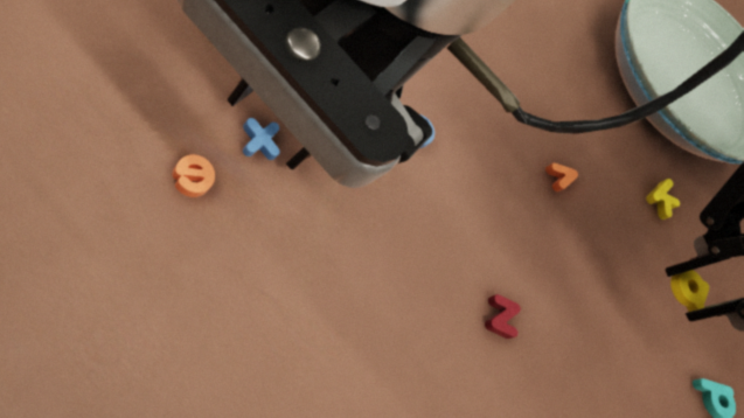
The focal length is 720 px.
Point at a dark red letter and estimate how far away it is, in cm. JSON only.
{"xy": [495, 322], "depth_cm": 49.2}
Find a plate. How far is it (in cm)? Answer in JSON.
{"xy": [635, 83], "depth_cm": 63.5}
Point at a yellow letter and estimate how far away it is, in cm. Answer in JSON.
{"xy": [693, 298], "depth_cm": 49.3}
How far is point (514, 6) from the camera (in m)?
0.66
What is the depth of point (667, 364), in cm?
55.3
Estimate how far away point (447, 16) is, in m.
0.29
